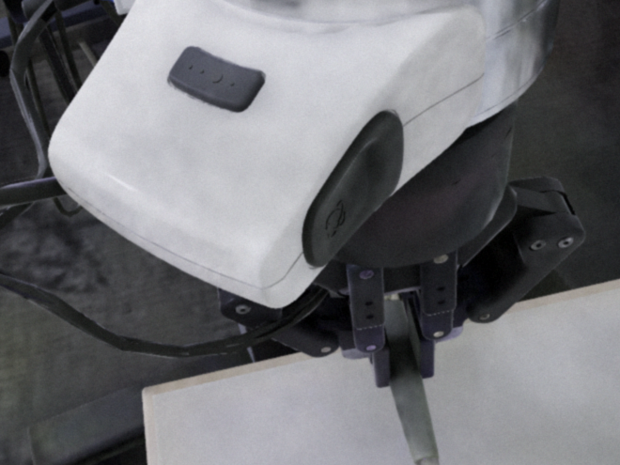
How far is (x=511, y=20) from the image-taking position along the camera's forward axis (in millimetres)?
152

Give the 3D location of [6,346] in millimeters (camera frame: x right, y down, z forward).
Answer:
(-429, 161, 1022)

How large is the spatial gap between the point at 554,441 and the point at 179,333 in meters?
0.673

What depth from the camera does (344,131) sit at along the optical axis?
0.134 m

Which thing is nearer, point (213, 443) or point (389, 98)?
point (389, 98)

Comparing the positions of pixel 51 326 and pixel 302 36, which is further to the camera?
pixel 51 326

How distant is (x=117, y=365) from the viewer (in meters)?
0.987

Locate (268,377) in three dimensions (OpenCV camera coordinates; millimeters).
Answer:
(-26, 91, 460)

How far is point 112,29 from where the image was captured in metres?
1.498

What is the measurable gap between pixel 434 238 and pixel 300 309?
84 millimetres

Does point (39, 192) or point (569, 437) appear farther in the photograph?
point (569, 437)

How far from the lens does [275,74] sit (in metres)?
0.143

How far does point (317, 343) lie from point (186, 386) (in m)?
0.199

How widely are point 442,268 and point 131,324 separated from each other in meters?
0.838

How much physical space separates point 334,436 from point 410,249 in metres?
0.251

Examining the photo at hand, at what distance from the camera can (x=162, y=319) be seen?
1029 mm

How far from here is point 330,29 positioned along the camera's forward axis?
0.142m

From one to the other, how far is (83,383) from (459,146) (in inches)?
35.05

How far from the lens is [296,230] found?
13.2cm

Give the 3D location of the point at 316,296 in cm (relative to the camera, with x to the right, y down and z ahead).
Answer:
(0.2, 2.4, 28.1)

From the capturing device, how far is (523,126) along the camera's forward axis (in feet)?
3.983

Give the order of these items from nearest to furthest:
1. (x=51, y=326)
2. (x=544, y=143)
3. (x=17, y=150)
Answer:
(x=51, y=326)
(x=544, y=143)
(x=17, y=150)

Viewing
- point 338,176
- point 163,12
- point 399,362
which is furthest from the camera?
point 399,362
